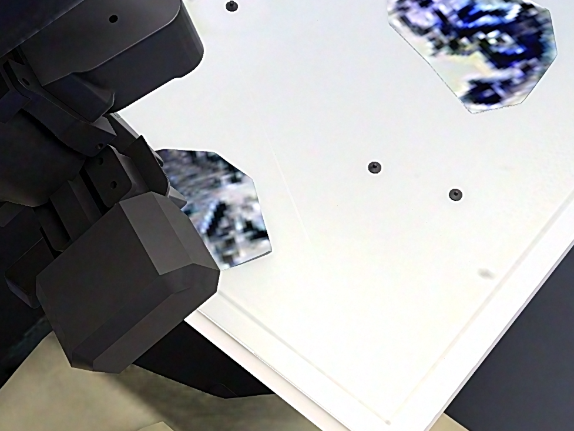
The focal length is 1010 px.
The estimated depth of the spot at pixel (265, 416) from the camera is 25.3in.
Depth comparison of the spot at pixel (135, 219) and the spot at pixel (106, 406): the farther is the spot at pixel (106, 406).
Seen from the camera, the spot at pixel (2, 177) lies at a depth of 14.1in.
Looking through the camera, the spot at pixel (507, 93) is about 21.2in away.
